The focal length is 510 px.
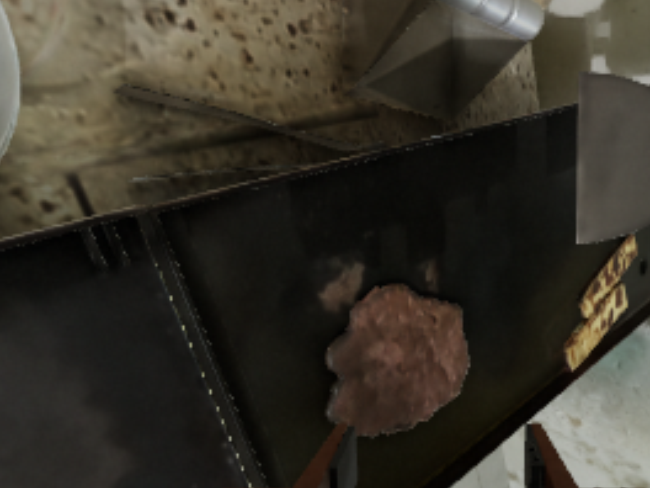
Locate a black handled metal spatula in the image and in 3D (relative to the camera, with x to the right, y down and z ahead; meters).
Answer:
[631, 131], at (0.229, -0.082, 0.349)

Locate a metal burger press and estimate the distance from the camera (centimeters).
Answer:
[454,13], 50.3 centimeters

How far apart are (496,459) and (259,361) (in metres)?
1.588

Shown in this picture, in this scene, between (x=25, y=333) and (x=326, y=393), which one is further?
(x=326, y=393)

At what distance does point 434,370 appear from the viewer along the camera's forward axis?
1.298 ft

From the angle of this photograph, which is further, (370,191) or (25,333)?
(370,191)

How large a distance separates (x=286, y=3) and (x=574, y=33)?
876mm

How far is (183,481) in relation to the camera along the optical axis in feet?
0.997

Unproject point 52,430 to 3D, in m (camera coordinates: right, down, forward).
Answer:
(-0.123, 0.094, 0.274)

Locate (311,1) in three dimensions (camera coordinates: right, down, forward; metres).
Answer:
(0.002, -0.177, 0.437)

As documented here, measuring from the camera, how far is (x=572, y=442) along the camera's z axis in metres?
1.338

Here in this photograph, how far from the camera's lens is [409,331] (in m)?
0.379

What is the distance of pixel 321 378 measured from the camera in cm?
35.4

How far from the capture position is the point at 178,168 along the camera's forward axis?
38.7cm

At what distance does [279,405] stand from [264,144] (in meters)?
0.192

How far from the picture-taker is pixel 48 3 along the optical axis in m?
0.357

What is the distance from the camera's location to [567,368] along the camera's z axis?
1.676 feet

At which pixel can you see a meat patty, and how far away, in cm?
(382, 348), 36.7 cm

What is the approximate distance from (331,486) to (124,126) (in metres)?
0.275
